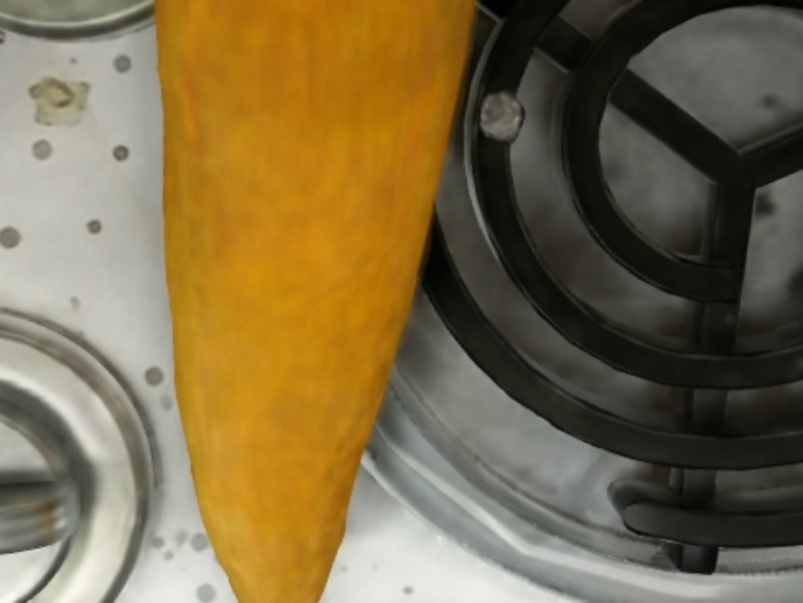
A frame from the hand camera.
Is the carrot at (331, 182) inside 10 cm of the manipulator's finger tips?
yes
